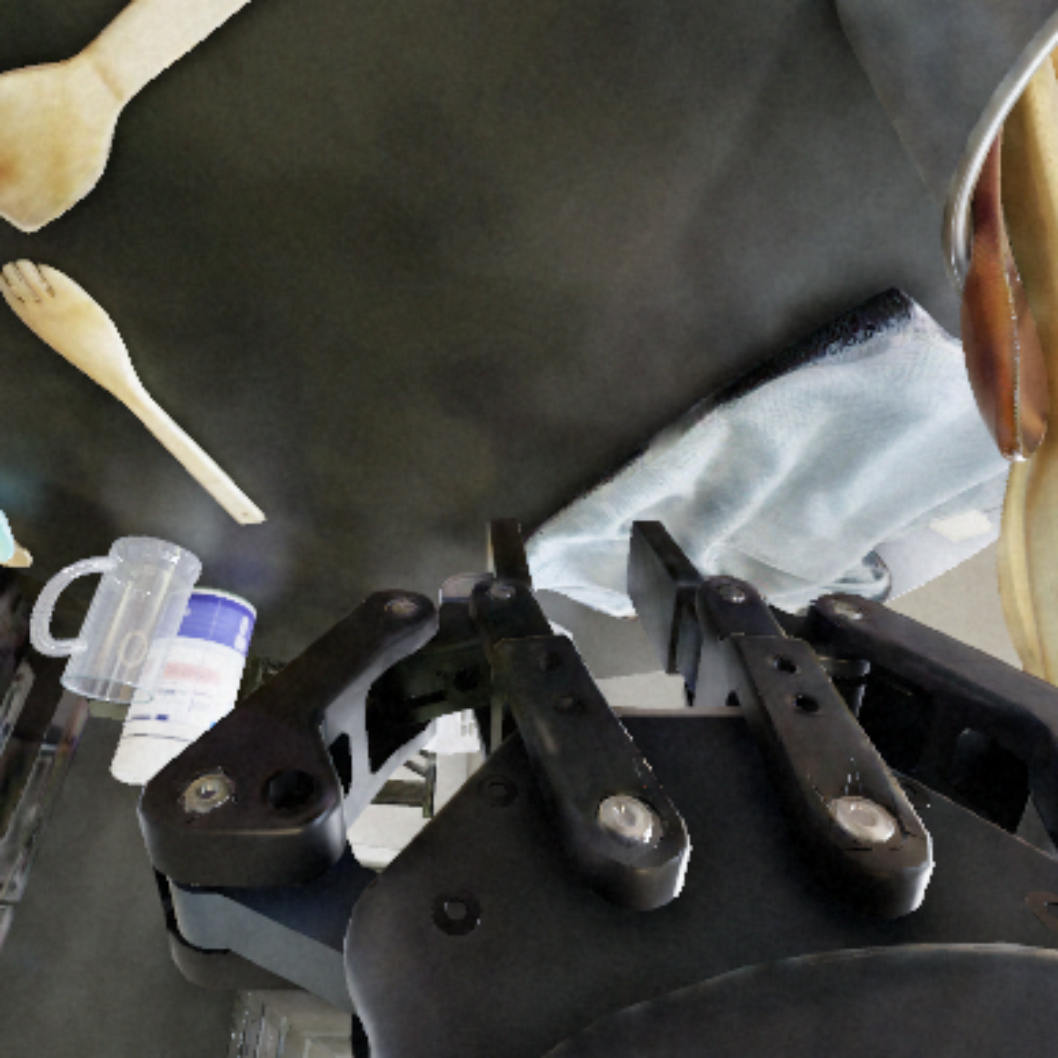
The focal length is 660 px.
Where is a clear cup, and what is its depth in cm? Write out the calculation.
Pixel: (126, 661)
Edges: (79, 695), (135, 537)
Size in the image = sqrt((135 - 79)^2 + (695 - 537)^2) = 168 px
True size ≈ 16.5 cm
Depth = focal length * true size / size in the image = 660 * 16.5 / 168 = 64.8 cm
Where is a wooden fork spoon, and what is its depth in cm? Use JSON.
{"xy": [61, 320], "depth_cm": 43.3}
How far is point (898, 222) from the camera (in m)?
0.344
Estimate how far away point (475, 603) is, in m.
0.121
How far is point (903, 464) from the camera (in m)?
0.484
